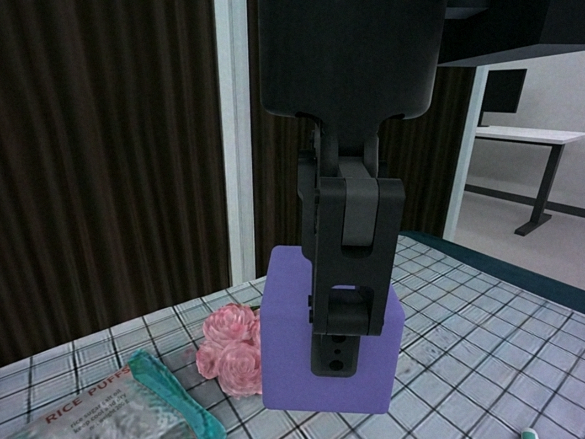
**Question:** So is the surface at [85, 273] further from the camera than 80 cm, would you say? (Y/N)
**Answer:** N

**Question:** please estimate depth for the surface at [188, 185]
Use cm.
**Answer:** The camera is 58.7 cm from the surface at [188, 185].

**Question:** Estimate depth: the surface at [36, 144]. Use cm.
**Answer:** Looks like 42.9 cm.

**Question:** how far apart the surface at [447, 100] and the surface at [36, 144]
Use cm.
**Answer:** About 101.9 cm.

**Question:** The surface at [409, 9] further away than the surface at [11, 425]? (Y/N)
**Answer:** N

